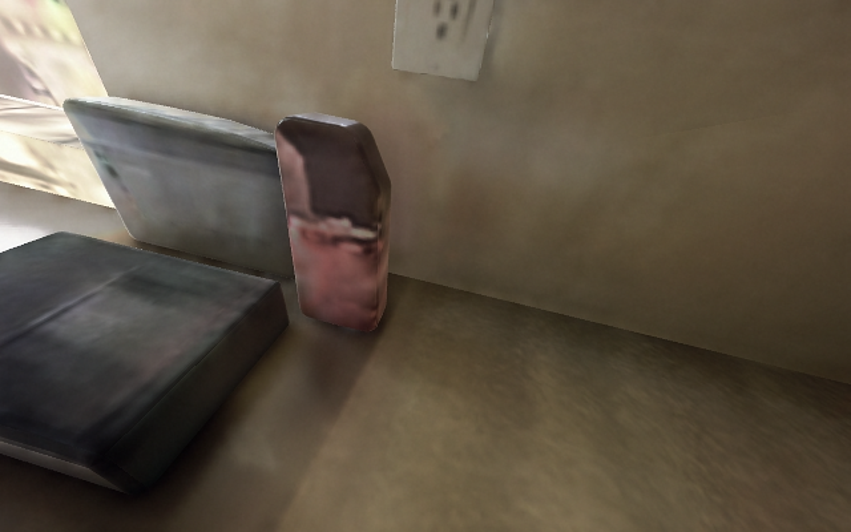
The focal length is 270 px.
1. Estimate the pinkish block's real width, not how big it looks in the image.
7.5 cm
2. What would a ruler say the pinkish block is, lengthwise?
16.6 cm
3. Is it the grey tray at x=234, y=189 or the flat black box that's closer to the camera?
the flat black box
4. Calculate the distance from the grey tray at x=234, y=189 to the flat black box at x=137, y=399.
17.2 cm
